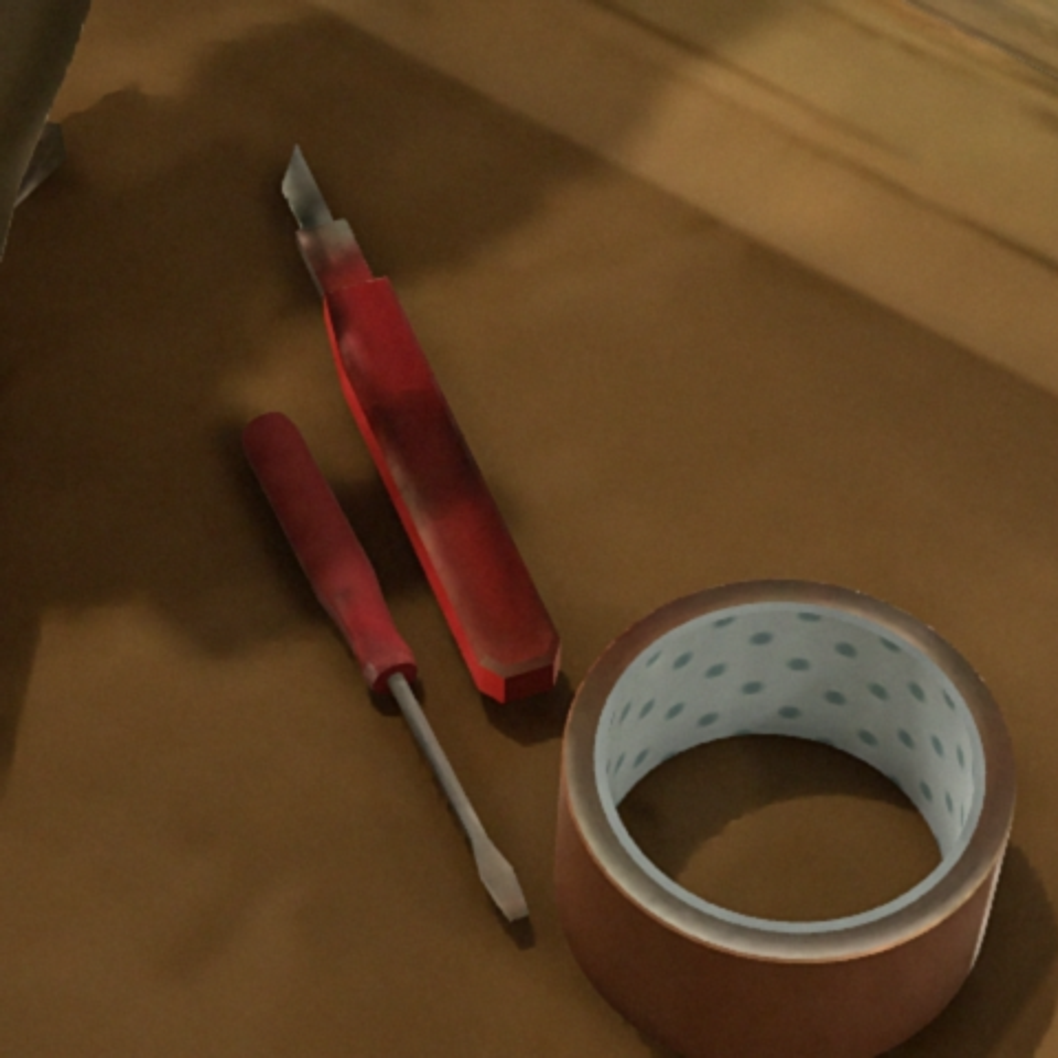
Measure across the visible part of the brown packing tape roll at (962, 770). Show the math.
Actual size ≈ 10.0 cm
Edge pixels: (557, 818), (1013, 818)
Size in the image = 1013 - 557 = 456 px
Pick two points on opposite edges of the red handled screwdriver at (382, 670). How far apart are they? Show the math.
Actual size ≈ 1.3 cm
Edge pixels: (364, 680), (414, 655)
Size in the image = √((414 - 364)² + (680 - 655)²) = 56 px
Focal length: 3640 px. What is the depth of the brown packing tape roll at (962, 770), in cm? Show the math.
Depth = focal length · actual size / size in the image = 3640 · 10.0 / 456 = 79.8 cm
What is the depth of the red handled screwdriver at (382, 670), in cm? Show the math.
Depth = focal length · actual size / size in the image = 3640 · 1.3 / 56 = 84.5 cm
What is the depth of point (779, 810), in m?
0.858
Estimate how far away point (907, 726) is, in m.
0.845
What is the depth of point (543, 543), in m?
0.900
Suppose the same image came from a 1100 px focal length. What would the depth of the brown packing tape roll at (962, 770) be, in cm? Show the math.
Depth = focal length · actual size / size in the image = 1100 · 10.0 / 456 = 24.1 cm
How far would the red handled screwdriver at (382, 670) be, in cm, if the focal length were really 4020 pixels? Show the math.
Depth = focal length · actual size / size in the image = 4020 · 1.3 / 56 = 93.3 cm
